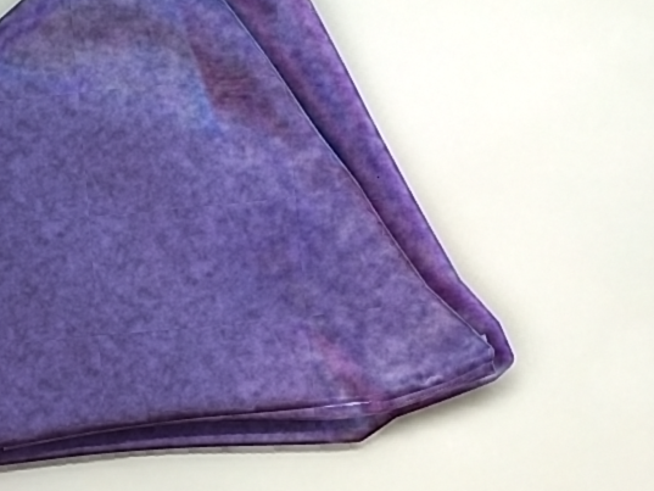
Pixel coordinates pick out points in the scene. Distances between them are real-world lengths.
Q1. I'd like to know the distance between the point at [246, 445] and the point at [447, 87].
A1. 0.106 meters

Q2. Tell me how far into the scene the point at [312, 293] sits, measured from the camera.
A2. 0.869 meters

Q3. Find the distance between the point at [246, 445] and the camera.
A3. 0.872 meters

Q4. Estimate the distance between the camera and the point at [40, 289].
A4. 0.870 meters

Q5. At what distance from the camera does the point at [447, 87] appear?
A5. 0.896 meters

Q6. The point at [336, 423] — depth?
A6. 0.873 meters

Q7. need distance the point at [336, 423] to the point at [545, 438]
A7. 0.052 meters

